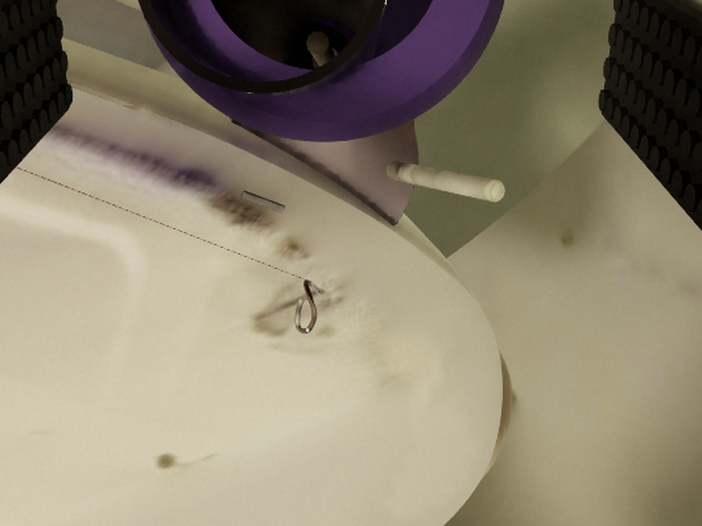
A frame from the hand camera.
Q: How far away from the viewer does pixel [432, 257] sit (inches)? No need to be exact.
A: Roughly 10 in.
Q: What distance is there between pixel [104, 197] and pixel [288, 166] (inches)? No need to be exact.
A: Roughly 2 in.
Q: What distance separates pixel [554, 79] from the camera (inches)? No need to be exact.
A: Roughly 21 in.
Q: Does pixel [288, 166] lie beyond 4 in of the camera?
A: Yes.
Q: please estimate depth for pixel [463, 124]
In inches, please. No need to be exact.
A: Roughly 21 in.
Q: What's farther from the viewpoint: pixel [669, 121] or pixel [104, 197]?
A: Pixel [104, 197].
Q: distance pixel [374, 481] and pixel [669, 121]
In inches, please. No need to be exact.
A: Roughly 7 in.
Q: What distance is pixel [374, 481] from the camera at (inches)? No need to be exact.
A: Roughly 10 in.
